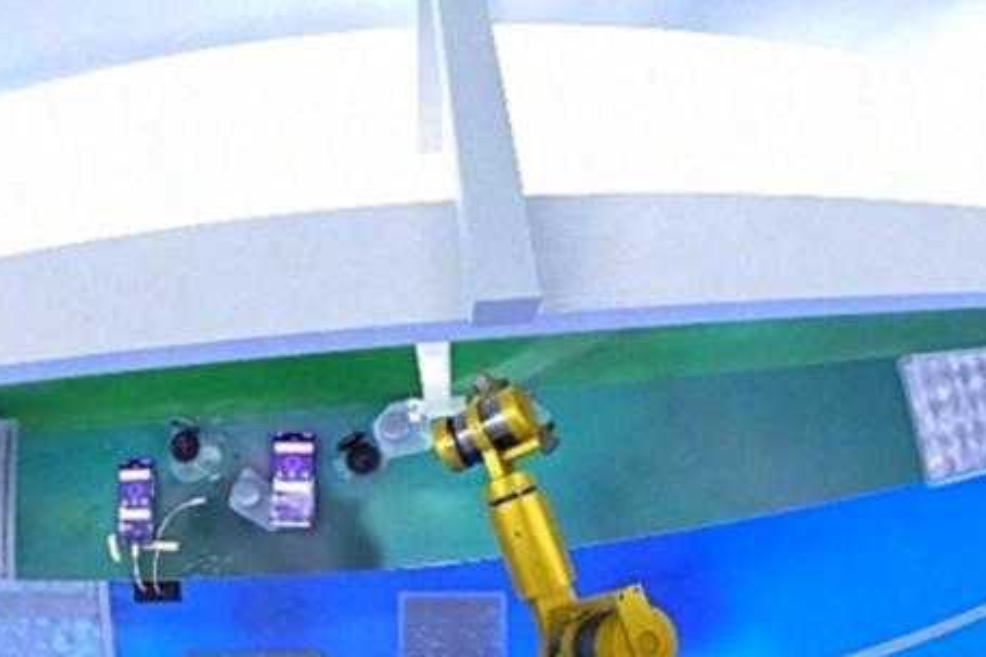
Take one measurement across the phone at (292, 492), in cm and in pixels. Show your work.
Actual size ≈ 16.2 cm
Edges: (291, 526), (294, 433)
Size in pixels = √((294 − 291)² + (526 − 433)²) = 93 px
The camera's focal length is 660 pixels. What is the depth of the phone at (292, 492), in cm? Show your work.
Distance from the camera = focal length × actual size ÷ size in pixels = 660 × 16.2 ÷ 93 = 115.0 cm
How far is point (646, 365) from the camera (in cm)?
122.7
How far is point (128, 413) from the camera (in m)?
1.126
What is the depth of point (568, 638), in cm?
59.9
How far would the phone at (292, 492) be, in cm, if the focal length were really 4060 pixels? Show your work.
Distance from the camera = focal length × actual size ÷ size in pixels = 4060 × 16.2 ÷ 93 = 707.2 cm
